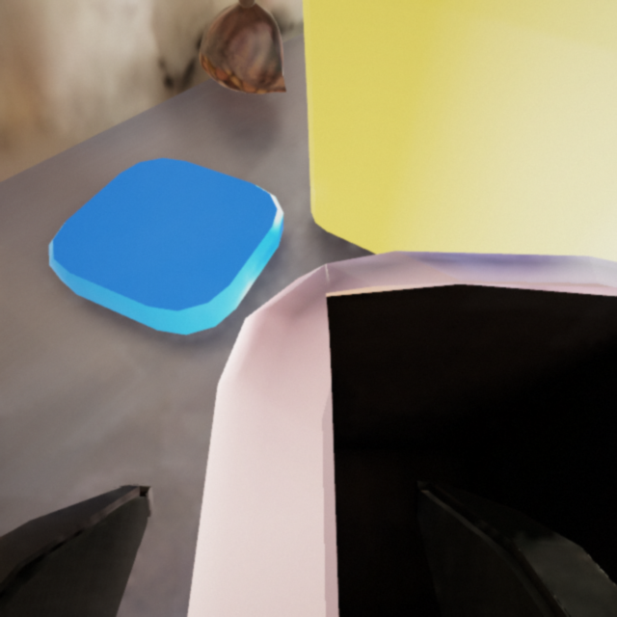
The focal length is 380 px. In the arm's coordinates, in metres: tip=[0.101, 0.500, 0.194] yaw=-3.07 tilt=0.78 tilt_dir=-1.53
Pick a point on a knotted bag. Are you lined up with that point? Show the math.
Knotted bag: at (254, 53)
Going straight down, the gripper lands at: (292, 531)
Error right in the picture ≈ -0.036 m
Error up in the picture ≈ 0.303 m
Picture right, in the arm's axes = (cos(yaw), sin(yaw)) = (cos(-3.07), sin(-3.07)) = (-0.997, -0.072)
Picture up, in the arm's axes = (-sin(yaw), cos(yaw)) = (0.072, -0.997)
Move = error right × picture right + error up × picture up = -0.036 × (-0.997, -0.072) + 0.303 × (0.072, -0.997) = (0.058, -0.299) m
Target = tip + move = (0.101, 0.500) + (0.058, -0.299) = (0.159, 0.201) m
Distance to move = √(0.058² + (-0.299)²) = 0.305 m
Lined up (within 0.02 m)? 0.305 ≥ 0.02, so no
